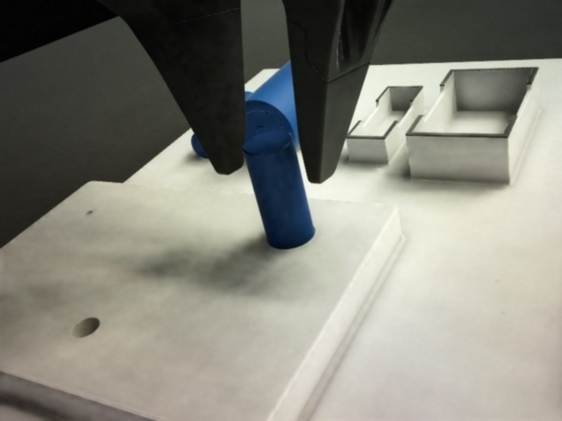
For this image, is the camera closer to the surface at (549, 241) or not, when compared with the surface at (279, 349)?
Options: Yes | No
No
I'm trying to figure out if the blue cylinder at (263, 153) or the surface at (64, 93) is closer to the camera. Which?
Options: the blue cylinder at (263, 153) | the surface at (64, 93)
the blue cylinder at (263, 153)
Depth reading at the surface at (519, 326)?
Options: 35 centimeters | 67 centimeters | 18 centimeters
18 centimeters
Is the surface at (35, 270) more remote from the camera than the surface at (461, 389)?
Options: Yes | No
Yes
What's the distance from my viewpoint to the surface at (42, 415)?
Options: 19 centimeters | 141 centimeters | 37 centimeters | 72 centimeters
19 centimeters
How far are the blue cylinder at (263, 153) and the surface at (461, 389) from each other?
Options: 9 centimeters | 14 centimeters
9 centimeters
